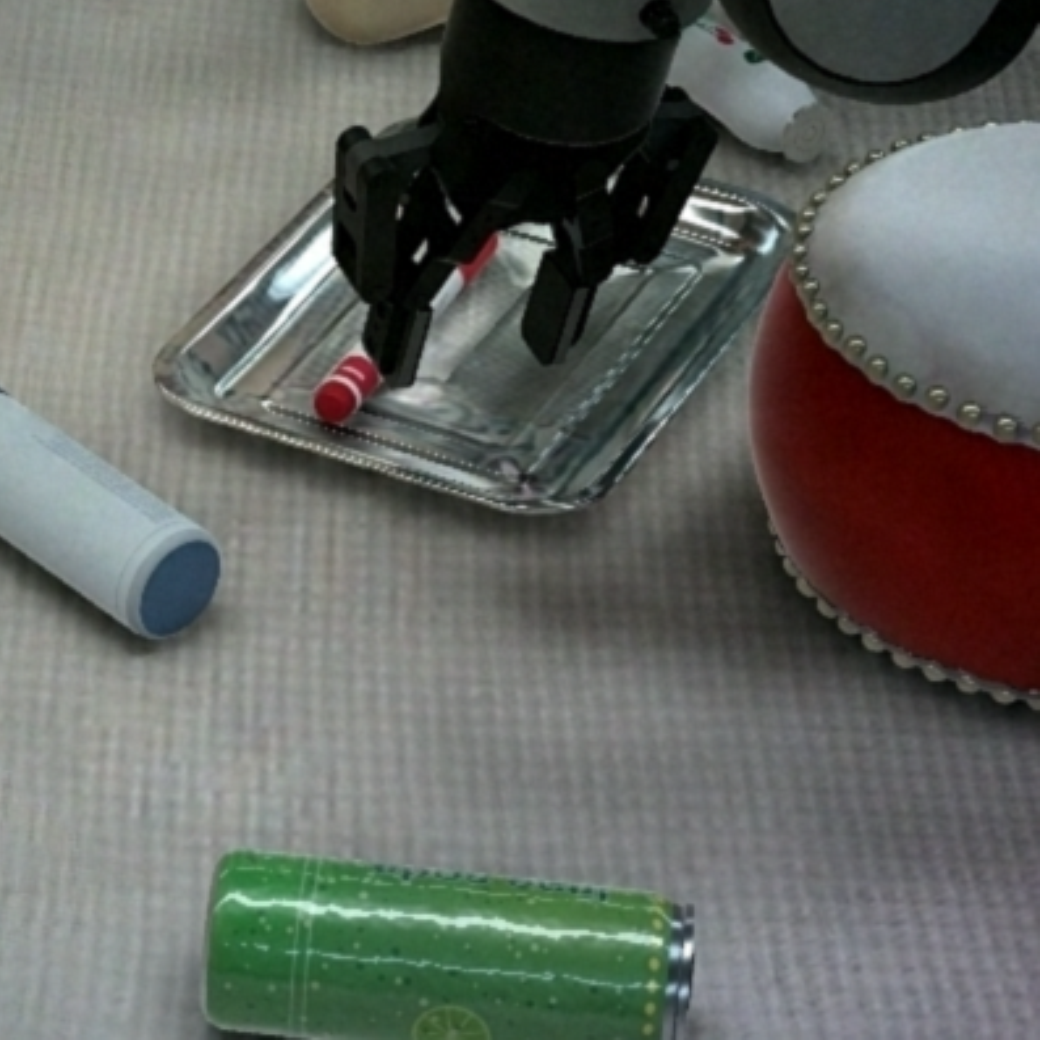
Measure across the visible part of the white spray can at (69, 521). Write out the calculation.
Physical size ~ 4.4 cm
Edge pixels: (40, 565), (109, 464)
Apparent size = sqrt((109 - 40)**2 + (565 - 464)**2) = 122 px
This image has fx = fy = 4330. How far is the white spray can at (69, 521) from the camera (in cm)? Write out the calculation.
Depth = focal length * physical size / apparent size = 4330 * 4.4 / 122 = 156.2 cm
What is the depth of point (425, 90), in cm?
186.4
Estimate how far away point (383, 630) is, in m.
1.532
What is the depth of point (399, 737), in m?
1.480
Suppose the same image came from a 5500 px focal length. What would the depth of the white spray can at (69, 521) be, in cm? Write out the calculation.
Depth = focal length * physical size / apparent size = 5500 * 4.4 / 122 = 198.4 cm
